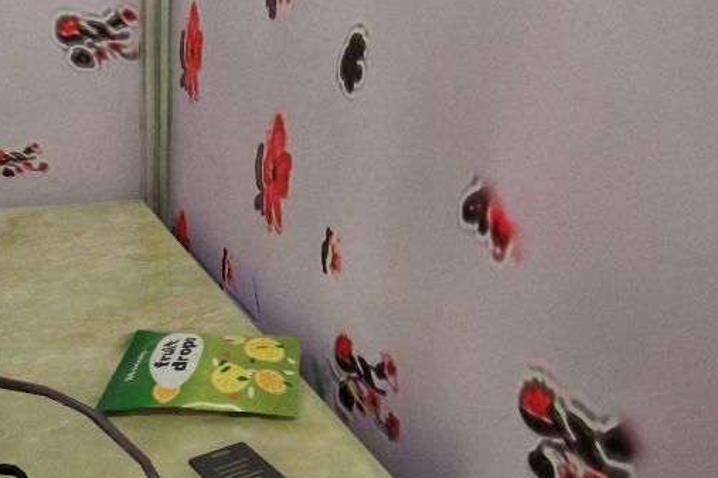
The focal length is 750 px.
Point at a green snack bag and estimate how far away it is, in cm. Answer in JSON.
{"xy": [274, 391], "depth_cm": 61.1}
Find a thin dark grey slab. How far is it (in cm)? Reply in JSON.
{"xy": [240, 465], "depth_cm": 53.0}
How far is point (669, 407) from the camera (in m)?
0.378
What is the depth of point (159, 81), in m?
1.012
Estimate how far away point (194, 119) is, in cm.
95.3
